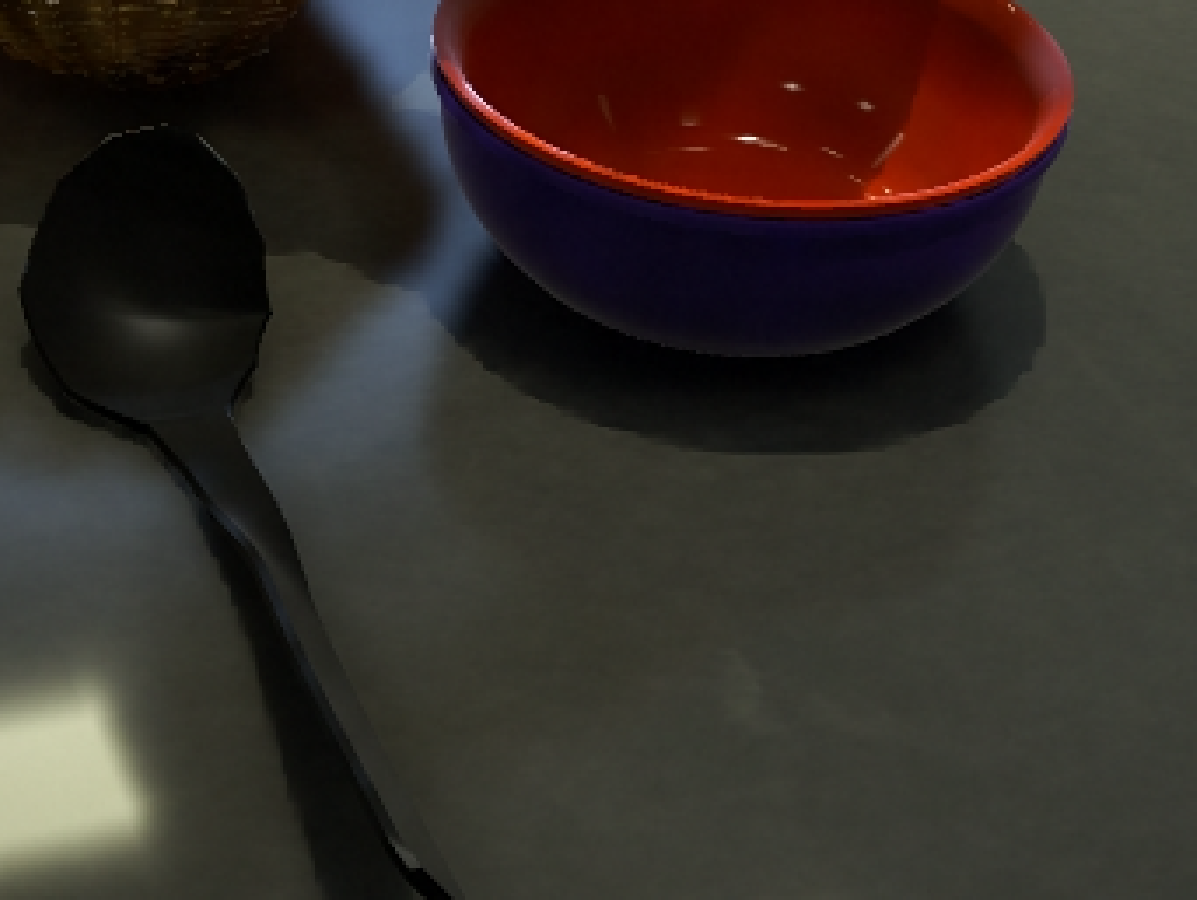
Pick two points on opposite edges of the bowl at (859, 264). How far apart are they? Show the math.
Physical size ~ 11.3 cm
Edge pixels: (459, 180), (1004, 249)
Size in pixels = sqrt((1004 - 459)**2 + (249 - 180)**2) = 549 px
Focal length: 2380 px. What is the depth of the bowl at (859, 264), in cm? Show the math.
Distance from the camera = focal length * physical size / size in pixels = 2380 * 11.3 / 549 = 49.0 cm
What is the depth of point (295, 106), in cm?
57.6
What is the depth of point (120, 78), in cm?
57.0
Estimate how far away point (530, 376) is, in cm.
49.6
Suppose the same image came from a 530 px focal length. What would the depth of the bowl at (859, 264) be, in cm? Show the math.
Distance from the camera = focal length * physical size / size in pixels = 530 * 11.3 / 549 = 10.9 cm
